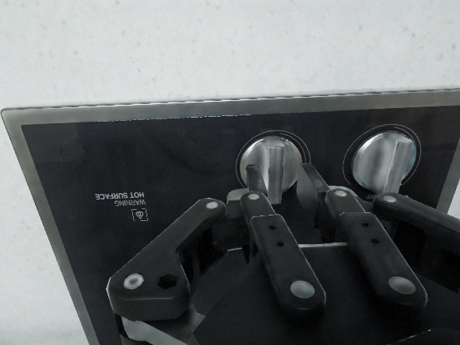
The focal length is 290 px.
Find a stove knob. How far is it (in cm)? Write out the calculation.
Position in the image: (384, 149)
Opposite edges: (366, 189), (399, 132)
Size in pixels = sqrt((399 - 366)^2 + (189 - 132)^2) = 66 px
Real size: about 4.1 cm
Distance = focal length * real size / size in pixels = 290 * 4.1 / 66 = 18.0 cm
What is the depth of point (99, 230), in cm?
21.4
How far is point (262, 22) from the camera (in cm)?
16.1
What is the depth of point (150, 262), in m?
0.089
